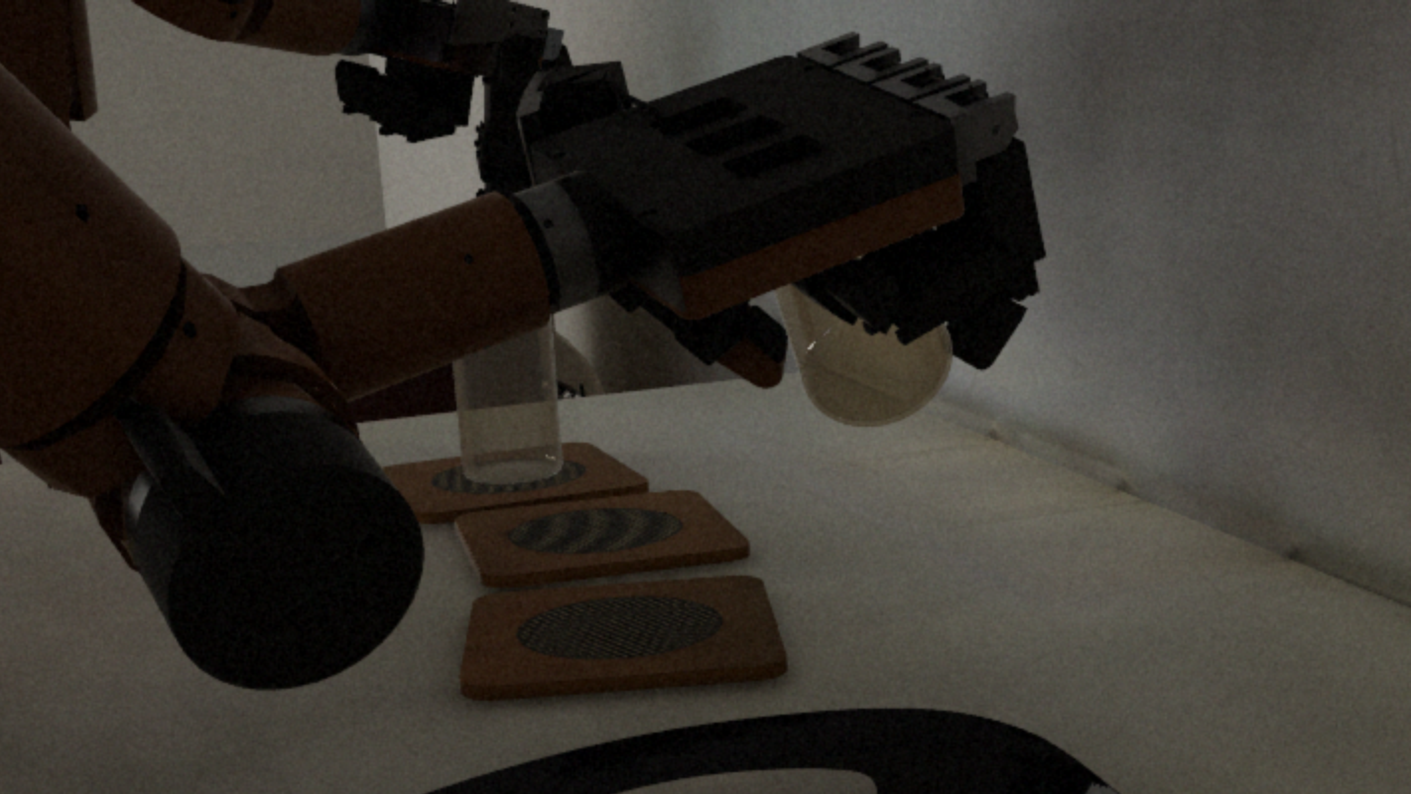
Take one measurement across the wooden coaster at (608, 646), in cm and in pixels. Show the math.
Actual size ≈ 14.9 cm
Edges: (464, 649), (777, 625)
Size in pixels = sqrt((777 - 464)^2 + (649 - 625)^2) = 314 px
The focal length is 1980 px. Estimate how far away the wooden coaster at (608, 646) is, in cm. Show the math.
Depth = focal length * actual size / size in pixels = 1980 * 14.9 / 314 = 94.0 cm
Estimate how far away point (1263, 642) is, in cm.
91.6
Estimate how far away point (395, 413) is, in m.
1.839
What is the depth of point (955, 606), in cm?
99.3
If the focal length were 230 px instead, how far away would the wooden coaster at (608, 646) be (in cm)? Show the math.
Depth = focal length * actual size / size in pixels = 230 * 14.9 / 314 = 10.9 cm
